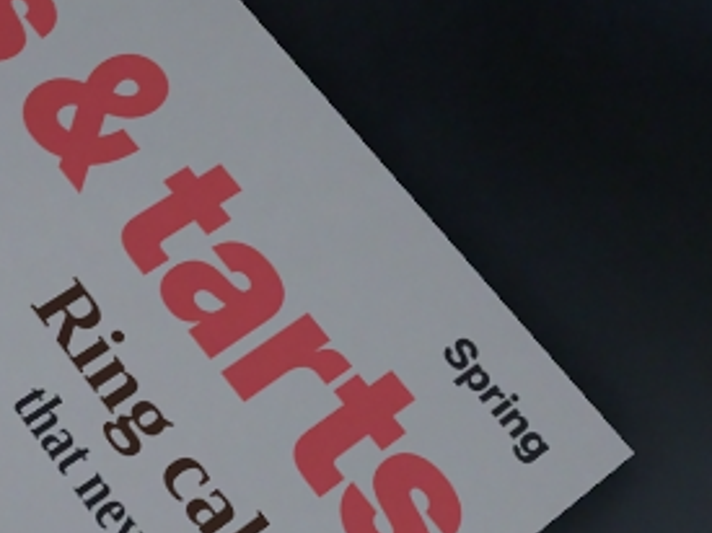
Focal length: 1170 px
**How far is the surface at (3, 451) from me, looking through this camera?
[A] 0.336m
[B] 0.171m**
B

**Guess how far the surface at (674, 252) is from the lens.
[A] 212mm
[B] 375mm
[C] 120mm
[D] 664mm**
A

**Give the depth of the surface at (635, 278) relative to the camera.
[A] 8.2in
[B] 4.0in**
A

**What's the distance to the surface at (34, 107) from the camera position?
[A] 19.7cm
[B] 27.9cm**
A

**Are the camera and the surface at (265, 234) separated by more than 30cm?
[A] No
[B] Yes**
A

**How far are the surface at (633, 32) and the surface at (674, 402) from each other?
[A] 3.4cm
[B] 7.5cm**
B

